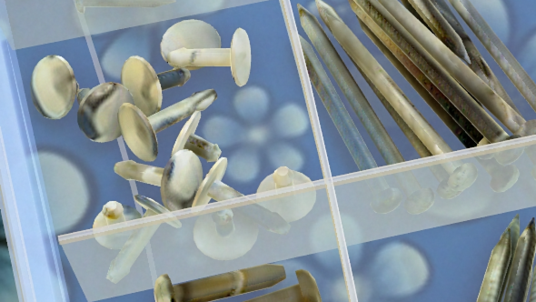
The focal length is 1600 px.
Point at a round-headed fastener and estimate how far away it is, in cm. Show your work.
Pixel: (104, 117)
Opposite edges: (105, 82), (107, 141)
Size in the image = sqrt((107 - 105)**2 + (141 - 82)**2) = 59 px
Physical size ~ 1.4 cm
Distance = focal length * physical size / size in the image = 1600 * 1.4 / 59 = 38.0 cm
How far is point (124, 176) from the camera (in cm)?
34.6
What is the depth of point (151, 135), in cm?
34.1
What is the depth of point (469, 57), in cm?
35.6
